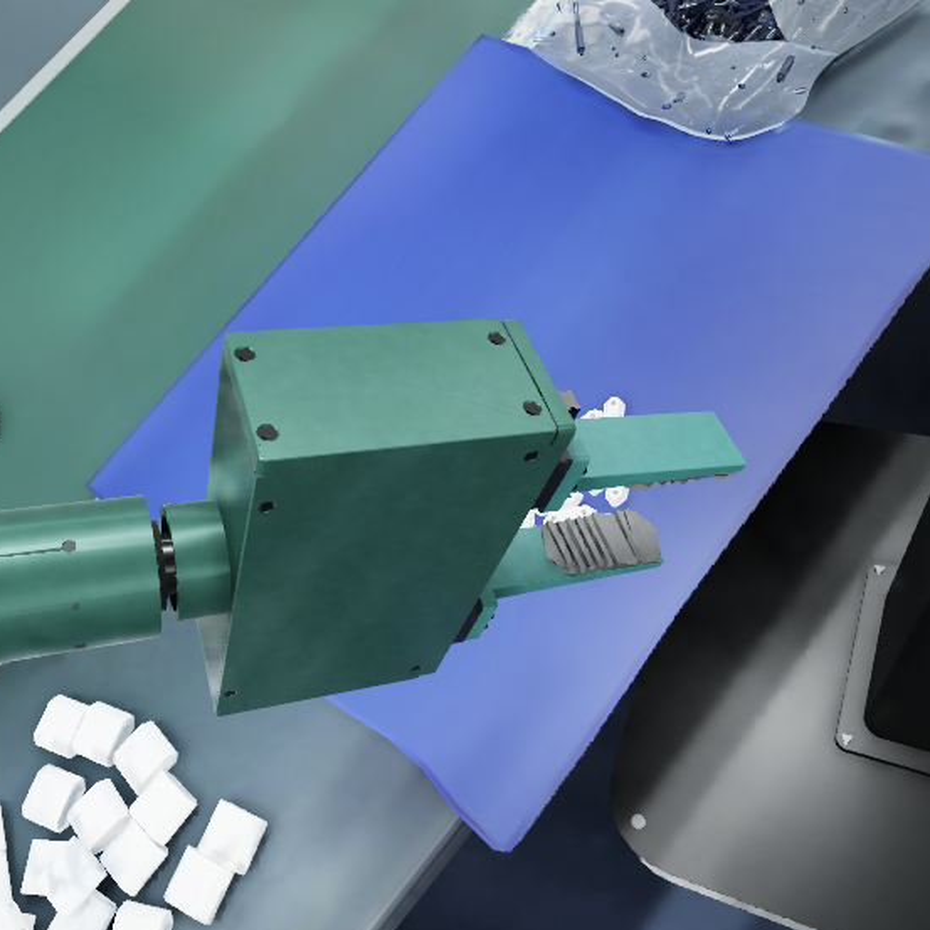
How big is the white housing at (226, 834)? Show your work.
Physical size ≈ 3.3 cm
Opposite edges: (208, 825), (256, 849)
Apparent size = sqrt((256 - 208)^2 + (849 - 825)^2) = 54 px
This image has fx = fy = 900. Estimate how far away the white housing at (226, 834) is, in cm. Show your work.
Depth = focal length * physical size / apparent size = 900 * 3.3 / 54 = 55.0 cm
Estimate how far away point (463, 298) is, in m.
0.666
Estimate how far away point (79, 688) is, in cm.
62.9
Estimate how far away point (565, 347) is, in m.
0.617
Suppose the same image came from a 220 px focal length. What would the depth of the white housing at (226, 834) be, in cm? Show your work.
Depth = focal length * physical size / apparent size = 220 * 3.3 / 54 = 13.4 cm
